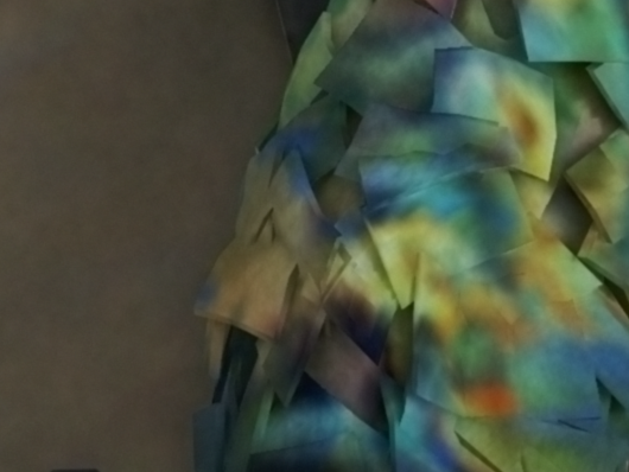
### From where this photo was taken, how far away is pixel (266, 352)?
That's 19.1 centimetres.

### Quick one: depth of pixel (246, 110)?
Somewhere near 27.3 centimetres.

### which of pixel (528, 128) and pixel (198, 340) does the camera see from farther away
Probably pixel (198, 340).

